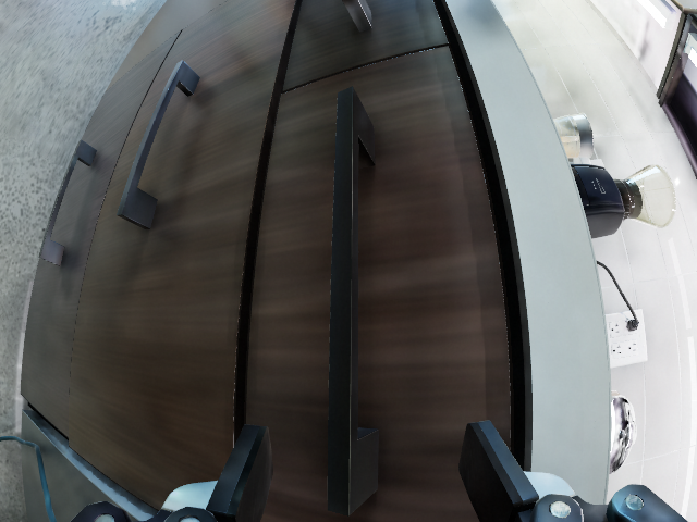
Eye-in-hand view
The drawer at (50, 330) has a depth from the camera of thirty-six centimetres.
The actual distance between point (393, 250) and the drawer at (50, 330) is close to fifty-two centimetres.
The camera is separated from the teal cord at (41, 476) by twenty-three centimetres.
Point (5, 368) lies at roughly forty-one centimetres from the camera.
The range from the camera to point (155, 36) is sixty-one centimetres.
